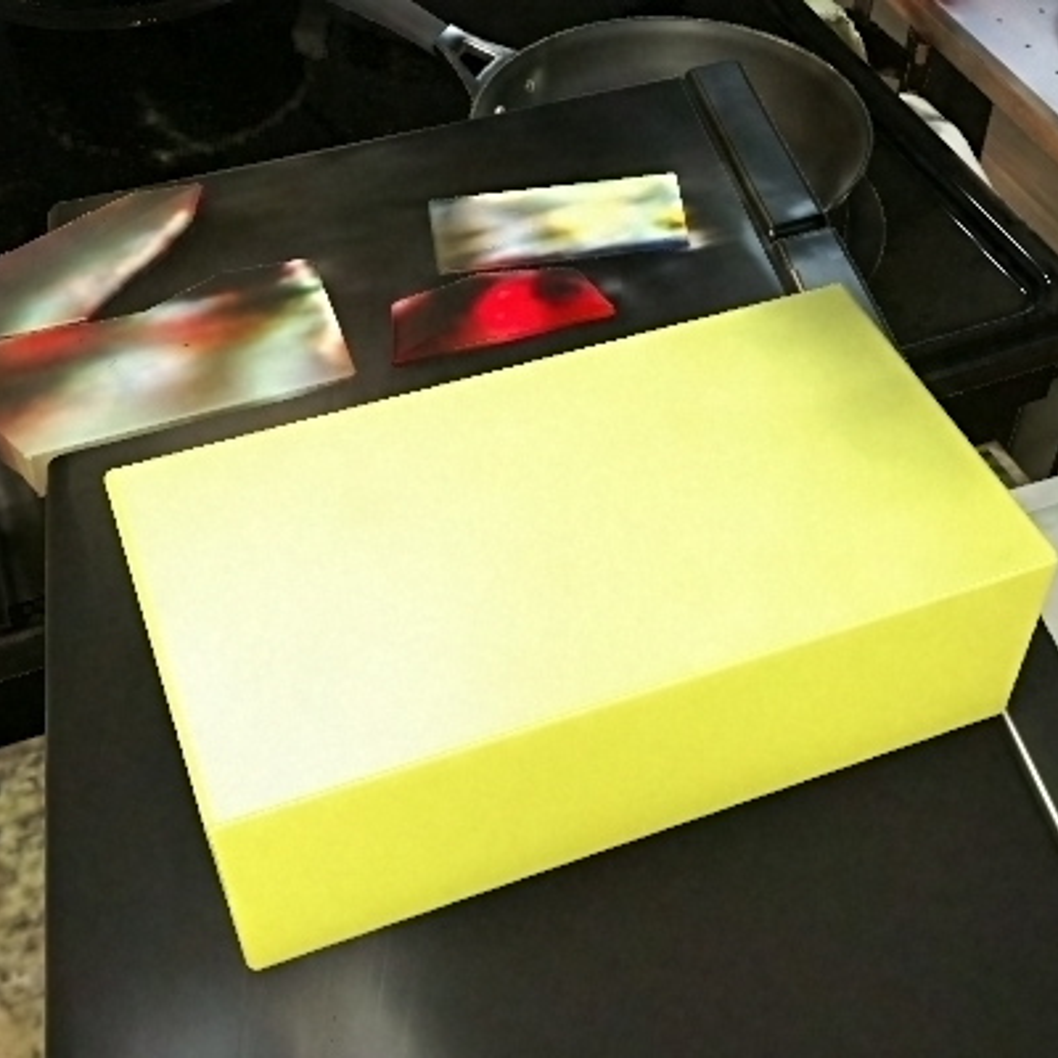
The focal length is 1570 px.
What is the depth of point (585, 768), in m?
0.301
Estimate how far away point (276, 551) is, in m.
0.310
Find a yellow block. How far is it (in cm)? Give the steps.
Position in the image: (424, 646)
Endpoints: (175, 722), (1004, 484)
Apparent size = sqrt((1004 - 175)^2 + (722 - 484)^2) = 862 px
Physical size ≈ 17.1 cm
Distance = focal length * physical size / apparent size = 1570 * 17.1 / 862 = 31.1 cm
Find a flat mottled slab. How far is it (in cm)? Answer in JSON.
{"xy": [292, 339], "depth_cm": 42.9}
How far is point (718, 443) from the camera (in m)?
0.332
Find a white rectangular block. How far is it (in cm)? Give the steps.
Position in the image: (585, 220)
Endpoints: (434, 238), (682, 209)
Apparent size = sqrt((682 - 434)^2 + (238 - 209)^2) = 250 px
Physical size ≈ 7.5 cm
Distance = focal length * physical size / apparent size = 1570 * 7.5 / 250 = 47.1 cm
